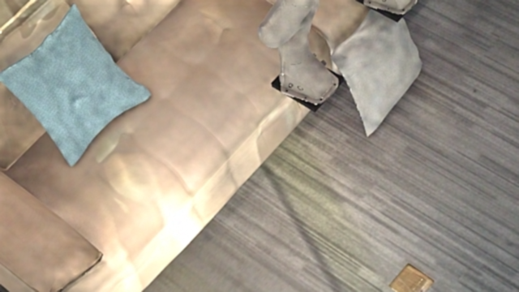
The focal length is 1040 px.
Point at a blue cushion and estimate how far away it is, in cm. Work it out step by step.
Pixel: (81, 92)
Edges: (38, 45), (106, 124)
Apparent size = √((106 - 38)² + (124 - 45)²) = 104 px
Real size ≈ 37.2 cm
Depth = focal length × real size / apparent size = 1040 × 37.2 / 104 = 372.0 cm
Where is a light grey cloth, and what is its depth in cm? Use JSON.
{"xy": [375, 71], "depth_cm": 401.9}
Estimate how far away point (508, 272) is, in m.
3.765
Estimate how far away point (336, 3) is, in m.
4.062
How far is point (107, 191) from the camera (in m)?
3.704
